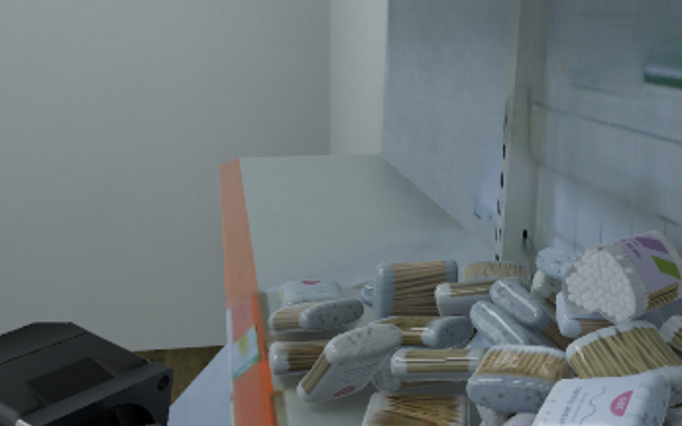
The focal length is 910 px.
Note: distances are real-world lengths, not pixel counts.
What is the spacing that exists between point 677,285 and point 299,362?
306mm

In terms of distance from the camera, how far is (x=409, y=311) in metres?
0.813

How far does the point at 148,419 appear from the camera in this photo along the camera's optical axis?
143mm

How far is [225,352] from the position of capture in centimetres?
136.1

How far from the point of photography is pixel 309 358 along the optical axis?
0.758 m

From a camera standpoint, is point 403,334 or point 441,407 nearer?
point 441,407

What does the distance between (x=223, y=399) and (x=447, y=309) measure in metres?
0.661

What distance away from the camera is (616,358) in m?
0.589

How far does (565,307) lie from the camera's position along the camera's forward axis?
66.3 centimetres

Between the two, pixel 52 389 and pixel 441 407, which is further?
pixel 441 407

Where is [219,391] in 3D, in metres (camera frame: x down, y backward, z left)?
(0.260, -1.368, 0.175)

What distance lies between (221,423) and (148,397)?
1.256 metres

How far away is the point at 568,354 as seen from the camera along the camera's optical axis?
0.619 meters

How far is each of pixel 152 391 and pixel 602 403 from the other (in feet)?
1.410

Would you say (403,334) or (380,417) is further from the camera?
(403,334)

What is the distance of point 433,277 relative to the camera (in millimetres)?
807

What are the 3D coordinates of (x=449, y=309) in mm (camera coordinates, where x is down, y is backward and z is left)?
(82, -772, -92)
